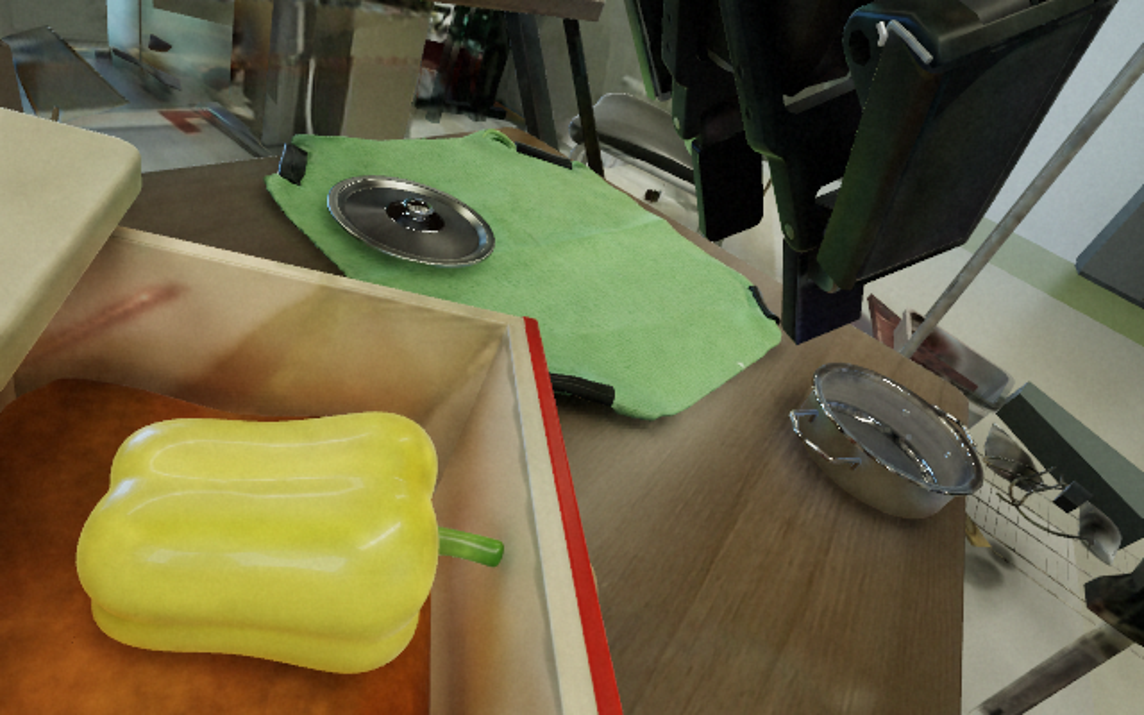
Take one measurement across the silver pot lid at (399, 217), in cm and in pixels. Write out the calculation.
True size ≈ 9.7 cm
Edges: (328, 194), (493, 248)
Apparent size = √((493 − 328)² + (248 − 194)²) = 174 px
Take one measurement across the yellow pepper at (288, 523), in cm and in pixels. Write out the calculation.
True size ≈ 4.4 cm
Edges: (285, 421), (294, 664)
Apparent size = √((294 − 285)² + (664 − 421)²) = 243 px
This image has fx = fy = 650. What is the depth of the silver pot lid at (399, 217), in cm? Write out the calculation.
Distance from the camera = focal length × true size ÷ apparent size = 650 × 9.7 ÷ 174 = 36.2 cm
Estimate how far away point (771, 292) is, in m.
0.520
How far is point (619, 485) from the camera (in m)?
0.285
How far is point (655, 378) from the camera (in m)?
0.357
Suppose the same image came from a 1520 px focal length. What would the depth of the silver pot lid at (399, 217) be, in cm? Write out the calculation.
Distance from the camera = focal length × true size ÷ apparent size = 1520 × 9.7 ÷ 174 = 84.7 cm
